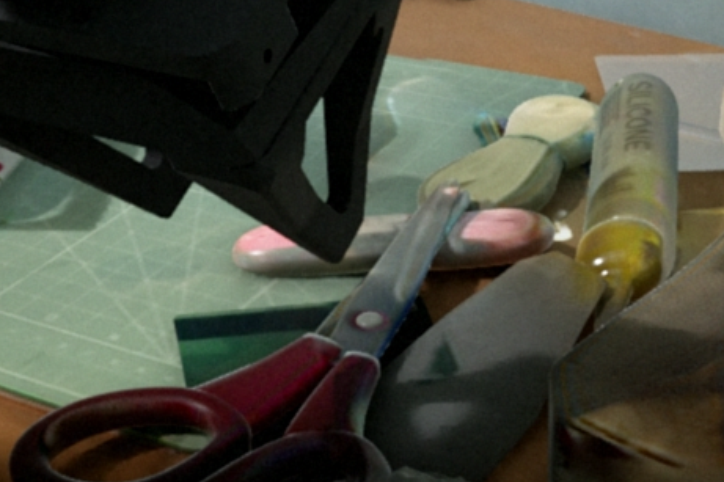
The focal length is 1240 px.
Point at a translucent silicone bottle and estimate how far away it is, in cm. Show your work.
Pixel: (646, 131)
Edges: (590, 176), (676, 181)
Size in the image = sqrt((676 - 590)^2 + (181 - 176)^2) = 86 px
Real size: about 3.0 cm
Distance from the camera = focal length * real size / size in the image = 1240 * 3.0 / 86 = 43.3 cm
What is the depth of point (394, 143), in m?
0.509
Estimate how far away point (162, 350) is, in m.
0.380
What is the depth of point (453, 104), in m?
0.543
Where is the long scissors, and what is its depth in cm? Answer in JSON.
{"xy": [231, 470], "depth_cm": 31.2}
